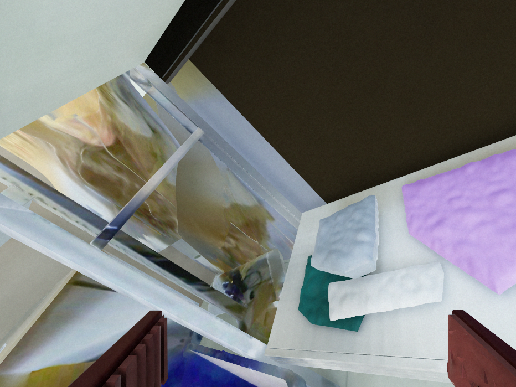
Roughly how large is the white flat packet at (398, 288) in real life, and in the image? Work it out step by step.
Real size ≈ 19.9 cm
Edges: (328, 302), (443, 280)
Apparent size = √((443 − 328)² + (302 − 280)²) = 117 px
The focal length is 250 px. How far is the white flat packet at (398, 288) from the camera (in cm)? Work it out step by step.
Depth = focal length × real size ÷ apparent size = 250 × 19.9 ÷ 117 = 42.5 cm
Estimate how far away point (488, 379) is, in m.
0.065
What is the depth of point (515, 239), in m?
0.352
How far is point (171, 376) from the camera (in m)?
0.630
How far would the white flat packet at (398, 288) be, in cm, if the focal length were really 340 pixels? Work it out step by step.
Depth = focal length × real size ÷ apparent size = 340 × 19.9 ÷ 117 = 57.8 cm
